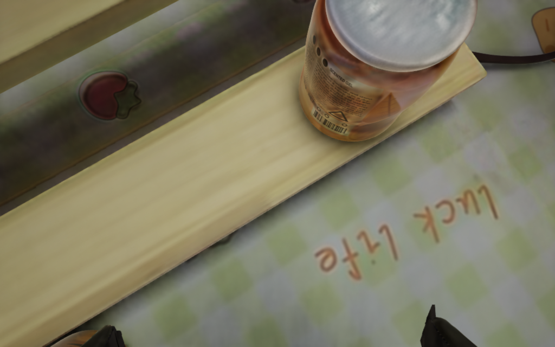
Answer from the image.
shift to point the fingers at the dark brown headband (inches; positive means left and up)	(-6.8, 1.6)
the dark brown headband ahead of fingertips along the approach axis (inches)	8.0
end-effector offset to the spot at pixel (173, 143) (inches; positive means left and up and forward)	(2.5, 0.1, 5.1)
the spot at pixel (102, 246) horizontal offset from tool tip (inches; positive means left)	3.9
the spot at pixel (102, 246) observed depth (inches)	7.8
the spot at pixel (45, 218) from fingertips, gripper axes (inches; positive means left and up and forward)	(5.3, -1.3, 4.0)
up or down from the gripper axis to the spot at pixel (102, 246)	down
